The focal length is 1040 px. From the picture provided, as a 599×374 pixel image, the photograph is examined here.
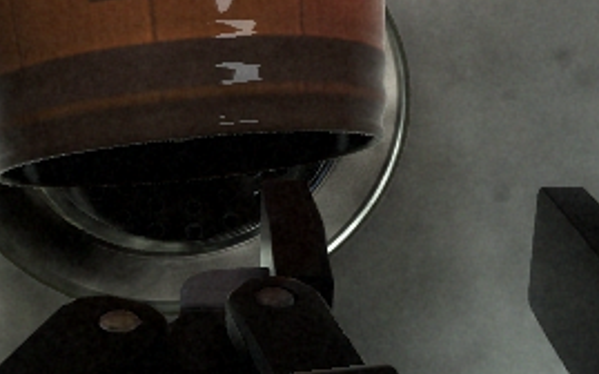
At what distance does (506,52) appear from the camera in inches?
10.53

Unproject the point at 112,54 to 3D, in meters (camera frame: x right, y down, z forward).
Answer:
(-0.033, -0.023, 0.182)

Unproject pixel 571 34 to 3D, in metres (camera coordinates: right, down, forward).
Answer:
(0.068, -0.039, 0.270)

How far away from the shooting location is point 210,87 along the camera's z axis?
18.3 centimetres

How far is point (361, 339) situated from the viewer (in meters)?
0.24

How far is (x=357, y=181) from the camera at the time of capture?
0.25 metres

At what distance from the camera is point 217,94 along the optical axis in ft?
0.60

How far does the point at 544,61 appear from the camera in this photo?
267 mm

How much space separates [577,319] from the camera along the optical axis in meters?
0.15

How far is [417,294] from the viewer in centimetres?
24.2

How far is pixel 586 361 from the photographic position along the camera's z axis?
151mm

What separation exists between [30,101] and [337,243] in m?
0.09

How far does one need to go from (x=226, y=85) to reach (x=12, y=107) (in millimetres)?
43

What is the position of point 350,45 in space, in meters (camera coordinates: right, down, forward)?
(0.010, -0.027, 0.199)
